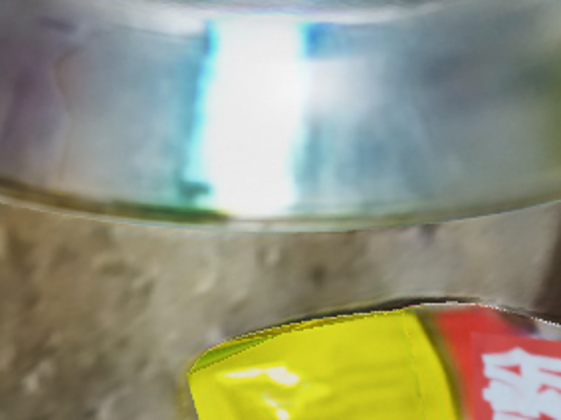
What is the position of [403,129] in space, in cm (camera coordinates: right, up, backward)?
(4.7, 3.1, -48.7)

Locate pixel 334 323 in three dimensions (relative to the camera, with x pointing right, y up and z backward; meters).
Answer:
(0.027, -0.057, -0.638)

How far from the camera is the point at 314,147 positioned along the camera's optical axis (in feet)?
1.620

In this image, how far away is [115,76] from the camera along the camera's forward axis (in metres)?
0.476

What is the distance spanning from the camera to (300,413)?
624 mm

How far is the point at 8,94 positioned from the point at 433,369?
26.4 centimetres

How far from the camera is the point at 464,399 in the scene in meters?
0.608

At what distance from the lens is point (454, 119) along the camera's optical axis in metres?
0.480

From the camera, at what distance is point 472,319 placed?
62.1 centimetres

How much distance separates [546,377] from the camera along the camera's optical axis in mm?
610

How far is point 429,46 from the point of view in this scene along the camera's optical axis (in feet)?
1.575

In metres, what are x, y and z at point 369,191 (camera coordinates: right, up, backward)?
(0.035, 0.007, -0.494)

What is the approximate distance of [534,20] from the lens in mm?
460
